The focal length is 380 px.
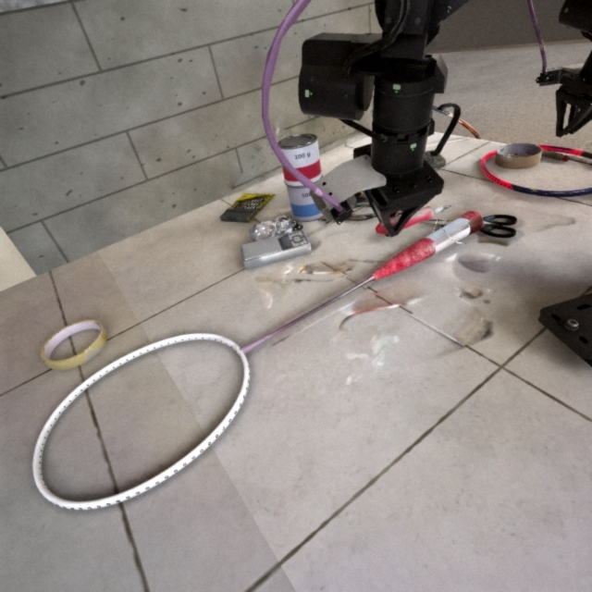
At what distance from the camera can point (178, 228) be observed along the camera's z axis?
2.683ft

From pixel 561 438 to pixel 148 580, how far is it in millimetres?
375

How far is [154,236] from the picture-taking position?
0.806 metres

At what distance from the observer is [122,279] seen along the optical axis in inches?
27.13

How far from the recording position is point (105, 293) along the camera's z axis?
2.174 ft

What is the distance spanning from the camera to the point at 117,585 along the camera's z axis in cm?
31.1

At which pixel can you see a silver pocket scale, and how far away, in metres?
(262, 251), 0.646 metres

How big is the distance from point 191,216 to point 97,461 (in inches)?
22.38

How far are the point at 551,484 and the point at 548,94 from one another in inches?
101.81

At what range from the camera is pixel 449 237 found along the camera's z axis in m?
0.576

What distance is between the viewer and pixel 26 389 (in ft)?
1.670

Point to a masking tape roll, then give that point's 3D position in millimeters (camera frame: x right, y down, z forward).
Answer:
(503,159), at (420, -276, 771)

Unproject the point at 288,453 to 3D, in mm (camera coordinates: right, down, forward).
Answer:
(-8, 155, 375)

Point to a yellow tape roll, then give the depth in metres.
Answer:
(55, 336), 0.570 metres

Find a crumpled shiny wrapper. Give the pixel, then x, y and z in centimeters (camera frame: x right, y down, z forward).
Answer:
(267, 231), at (-5.1, -11.6, 68.6)

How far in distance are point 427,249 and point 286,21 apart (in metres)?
0.395

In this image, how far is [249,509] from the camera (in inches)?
13.41

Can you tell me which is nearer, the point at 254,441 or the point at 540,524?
the point at 540,524

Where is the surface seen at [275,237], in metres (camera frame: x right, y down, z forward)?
(-0.037, -0.104, 0.676)

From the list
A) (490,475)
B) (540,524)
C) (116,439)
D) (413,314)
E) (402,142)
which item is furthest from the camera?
(413,314)

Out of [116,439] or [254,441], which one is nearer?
[254,441]
